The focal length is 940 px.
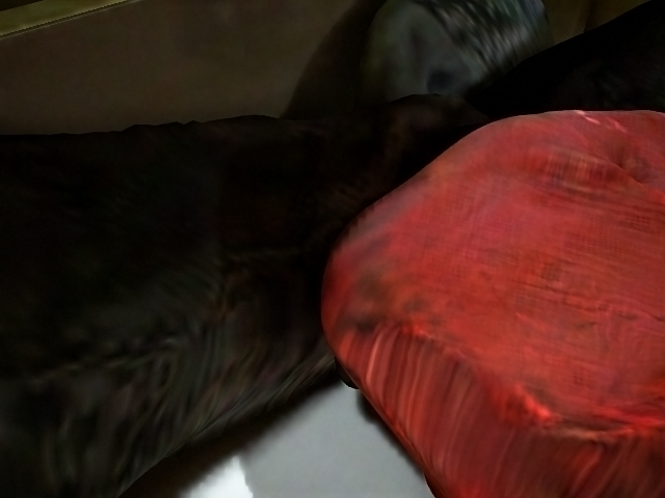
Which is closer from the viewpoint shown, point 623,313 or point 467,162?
point 623,313

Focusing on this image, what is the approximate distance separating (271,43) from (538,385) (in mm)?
148

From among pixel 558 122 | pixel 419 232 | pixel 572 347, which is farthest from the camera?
pixel 558 122

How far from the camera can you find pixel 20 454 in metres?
0.212

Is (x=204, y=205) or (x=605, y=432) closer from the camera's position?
(x=605, y=432)

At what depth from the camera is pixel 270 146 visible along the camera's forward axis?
1.020 feet

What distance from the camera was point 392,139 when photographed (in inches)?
12.73

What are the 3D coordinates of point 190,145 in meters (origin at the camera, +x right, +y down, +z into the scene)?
(-0.043, -0.032, 0.289)

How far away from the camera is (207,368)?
264 mm

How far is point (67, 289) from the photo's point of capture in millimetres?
223

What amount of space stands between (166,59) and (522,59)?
17.1 centimetres

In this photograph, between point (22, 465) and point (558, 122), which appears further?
point (558, 122)

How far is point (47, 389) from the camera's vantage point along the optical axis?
8.41 inches

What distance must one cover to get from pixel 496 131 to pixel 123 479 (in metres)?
0.148

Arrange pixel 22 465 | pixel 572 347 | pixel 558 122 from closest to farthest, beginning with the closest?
pixel 22 465 < pixel 572 347 < pixel 558 122

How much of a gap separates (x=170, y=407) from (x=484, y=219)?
10.2cm

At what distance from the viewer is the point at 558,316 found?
0.246 metres

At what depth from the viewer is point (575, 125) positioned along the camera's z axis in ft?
0.996

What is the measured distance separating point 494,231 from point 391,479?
0.097m

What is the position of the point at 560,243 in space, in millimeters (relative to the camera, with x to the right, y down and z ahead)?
(64, -2, 266)

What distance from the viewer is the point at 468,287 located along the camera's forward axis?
250mm

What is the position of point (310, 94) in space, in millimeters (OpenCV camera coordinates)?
(-8, -56, 346)

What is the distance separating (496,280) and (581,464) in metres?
0.055
